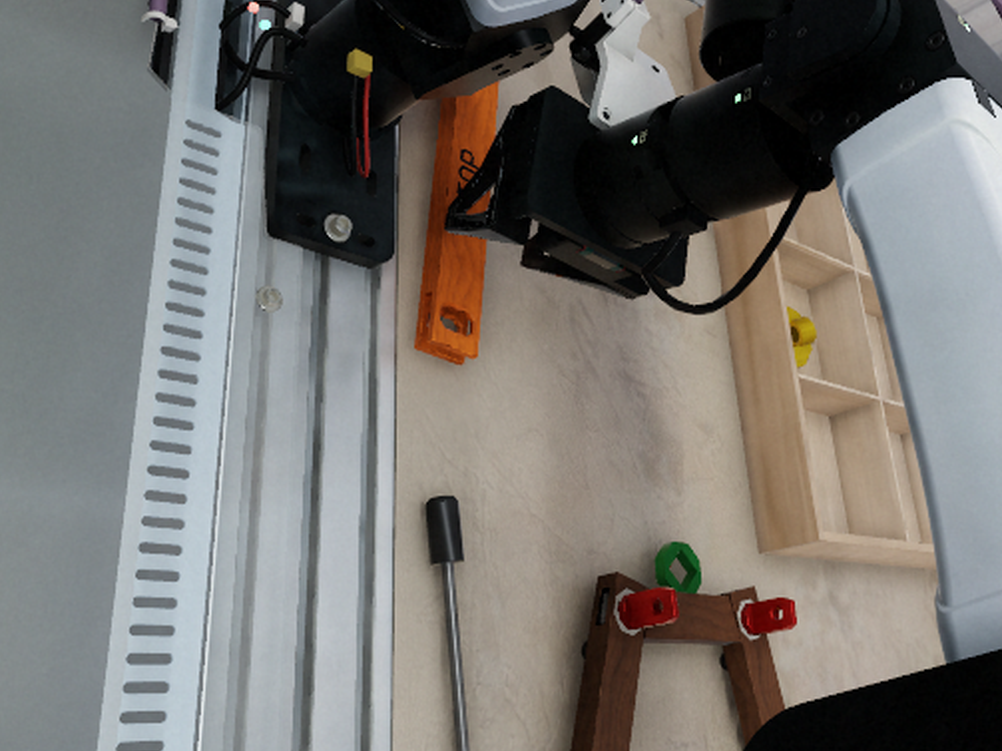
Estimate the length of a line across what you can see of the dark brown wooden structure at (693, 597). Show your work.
Physical size ≈ 5.4 cm
Edge pixels: (692, 643), (695, 551)
Size in pixels = √((695 − 692)² + (643 − 551)²) = 92 px
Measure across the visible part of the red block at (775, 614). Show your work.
Physical size ≈ 3.5 cm
Edge pixels: (741, 620), (796, 611)
Size in pixels = √((796 − 741)² + (620 − 611)²) = 56 px
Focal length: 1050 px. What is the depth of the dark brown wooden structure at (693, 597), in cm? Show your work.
Depth = focal length × physical size / size in pixels = 1050 × 5.4 / 92 = 61.6 cm
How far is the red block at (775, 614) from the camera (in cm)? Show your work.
Depth = focal length × physical size / size in pixels = 1050 × 3.5 / 56 = 65.6 cm
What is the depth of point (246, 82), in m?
0.513
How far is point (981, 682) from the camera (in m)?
0.242
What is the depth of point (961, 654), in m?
0.263
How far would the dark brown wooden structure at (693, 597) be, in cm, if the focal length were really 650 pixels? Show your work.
Depth = focal length × physical size / size in pixels = 650 × 5.4 / 92 = 38.2 cm
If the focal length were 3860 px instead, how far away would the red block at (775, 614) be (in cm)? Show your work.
Depth = focal length × physical size / size in pixels = 3860 × 3.5 / 56 = 241.2 cm
